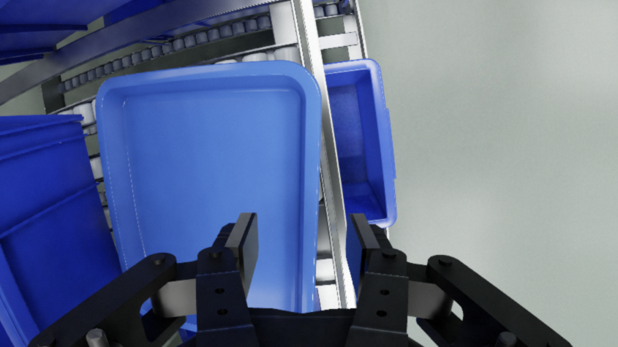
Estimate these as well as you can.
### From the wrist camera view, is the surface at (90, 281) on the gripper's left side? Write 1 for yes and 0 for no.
1

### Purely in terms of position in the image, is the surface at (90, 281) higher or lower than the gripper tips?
lower

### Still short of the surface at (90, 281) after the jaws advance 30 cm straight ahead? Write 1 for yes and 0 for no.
0

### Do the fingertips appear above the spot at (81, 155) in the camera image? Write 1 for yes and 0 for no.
0

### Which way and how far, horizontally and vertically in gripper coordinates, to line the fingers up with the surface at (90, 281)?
left 24.9 cm and down 14.2 cm

